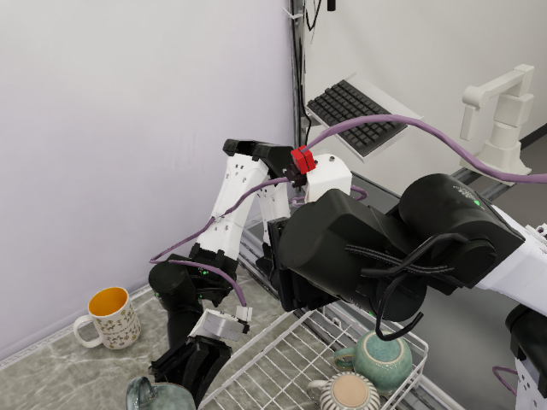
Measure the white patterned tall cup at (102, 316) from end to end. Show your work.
True size ≈ 13.0 cm
Edge pixels: (94, 295), (115, 349)
Size in the image = √((115 - 94)² + (349 - 295)²) = 58 px
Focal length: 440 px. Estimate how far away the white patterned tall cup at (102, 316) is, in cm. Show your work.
Distance = focal length · true size / size in the image = 440 · 13.0 / 58 = 98.6 cm
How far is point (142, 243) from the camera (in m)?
1.162
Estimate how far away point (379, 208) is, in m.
1.359
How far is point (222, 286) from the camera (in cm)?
71.9
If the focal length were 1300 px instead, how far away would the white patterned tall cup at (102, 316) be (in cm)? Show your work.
Distance = focal length · true size / size in the image = 1300 · 13.0 / 58 = 291.4 cm
